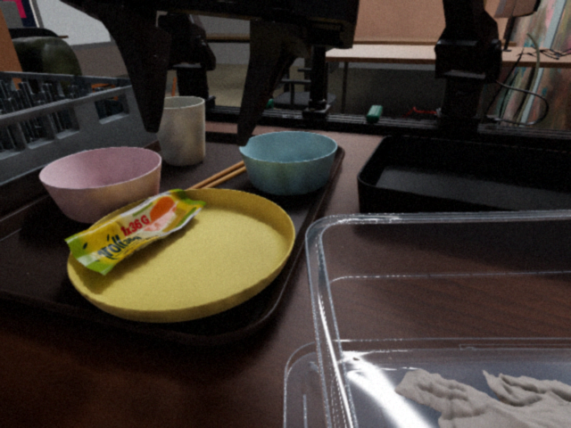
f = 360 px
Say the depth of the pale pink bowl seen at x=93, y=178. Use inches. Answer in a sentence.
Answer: The camera is 16.9 in from the pale pink bowl seen at x=93, y=178.
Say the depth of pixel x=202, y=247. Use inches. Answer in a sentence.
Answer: The camera is 12.8 in from pixel x=202, y=247.
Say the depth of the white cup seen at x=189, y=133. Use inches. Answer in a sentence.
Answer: The camera is 18.8 in from the white cup seen at x=189, y=133.
